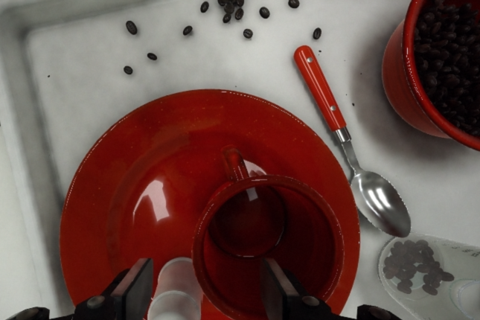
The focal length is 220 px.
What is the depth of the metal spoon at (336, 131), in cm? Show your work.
Real size ≈ 18.1 cm
Endpoints: (296, 64), (400, 237)
Size in pixels = sqrt((400 - 296)^2 + (237 - 64)^2) = 202 px
Distance = focal length * real size / size in pixels = 220 * 18.1 / 202 = 19.7 cm
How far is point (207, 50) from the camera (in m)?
0.215
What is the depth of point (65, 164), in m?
0.211
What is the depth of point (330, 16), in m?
0.217
